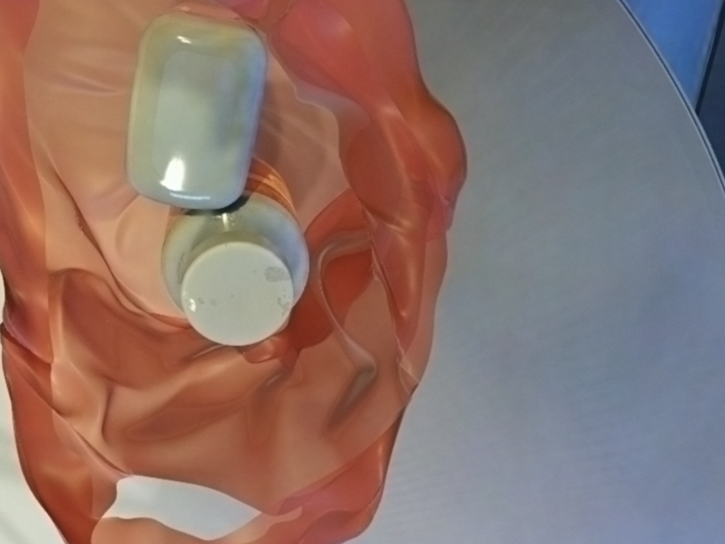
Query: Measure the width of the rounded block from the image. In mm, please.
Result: It's about 41 millimetres across.
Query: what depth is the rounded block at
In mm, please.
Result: That's 239 millimetres.
